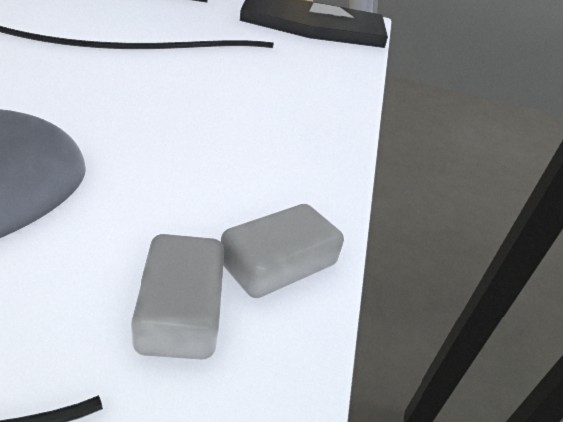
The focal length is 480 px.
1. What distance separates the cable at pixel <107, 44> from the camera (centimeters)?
31.3 cm.
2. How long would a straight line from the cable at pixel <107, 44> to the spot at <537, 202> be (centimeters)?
52.2 cm.
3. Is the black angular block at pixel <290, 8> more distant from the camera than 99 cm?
Nope.
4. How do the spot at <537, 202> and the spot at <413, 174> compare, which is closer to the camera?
The spot at <537, 202>.
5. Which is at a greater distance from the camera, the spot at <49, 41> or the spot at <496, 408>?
The spot at <496, 408>.
